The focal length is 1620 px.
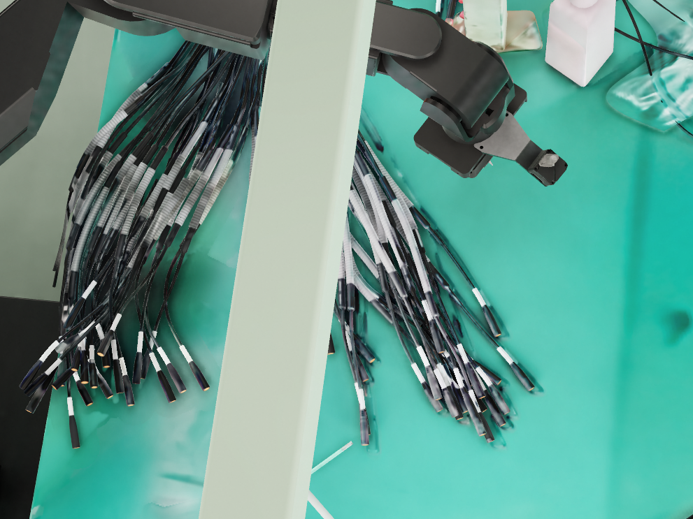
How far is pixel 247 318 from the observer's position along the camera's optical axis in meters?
0.705

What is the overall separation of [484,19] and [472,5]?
0.033 meters

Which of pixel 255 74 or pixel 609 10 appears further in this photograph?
pixel 255 74

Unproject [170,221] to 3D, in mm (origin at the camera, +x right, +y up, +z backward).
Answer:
(-183, 39, -1682)

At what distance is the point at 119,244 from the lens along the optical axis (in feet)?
5.433

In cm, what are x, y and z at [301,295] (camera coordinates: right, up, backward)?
(-2.0, -1.6, -70.5)

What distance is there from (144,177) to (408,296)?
0.304 meters

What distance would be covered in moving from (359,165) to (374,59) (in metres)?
0.224

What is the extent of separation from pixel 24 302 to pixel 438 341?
807 mm

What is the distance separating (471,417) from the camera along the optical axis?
1586 millimetres

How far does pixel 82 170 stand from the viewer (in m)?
1.711

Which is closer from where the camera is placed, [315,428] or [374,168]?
[315,428]

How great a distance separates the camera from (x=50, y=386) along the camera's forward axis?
2181 mm

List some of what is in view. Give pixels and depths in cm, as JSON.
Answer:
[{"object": "pink plastic bottle", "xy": [575, 49], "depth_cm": 160.0}, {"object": "clear plastic bag", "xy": [632, 95], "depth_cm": 166.0}]

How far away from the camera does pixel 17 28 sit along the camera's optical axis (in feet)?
4.707

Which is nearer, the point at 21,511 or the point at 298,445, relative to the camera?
the point at 298,445

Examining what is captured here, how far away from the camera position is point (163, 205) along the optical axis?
167.9 cm

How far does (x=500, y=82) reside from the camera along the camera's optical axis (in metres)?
1.454
